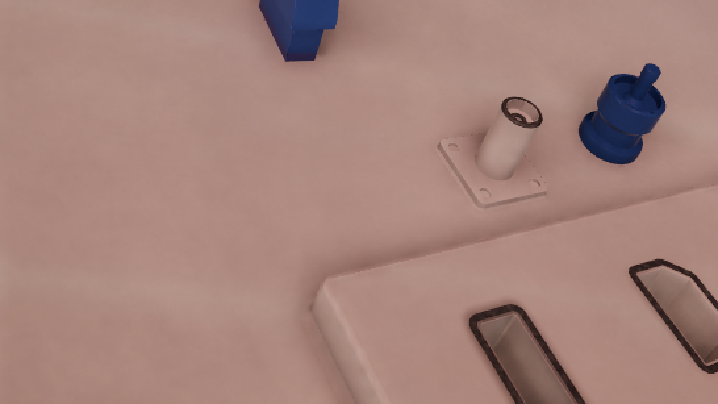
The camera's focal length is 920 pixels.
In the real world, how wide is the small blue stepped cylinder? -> Looks like 1.3 cm.
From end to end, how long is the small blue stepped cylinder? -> I make the small blue stepped cylinder about 2.3 cm.
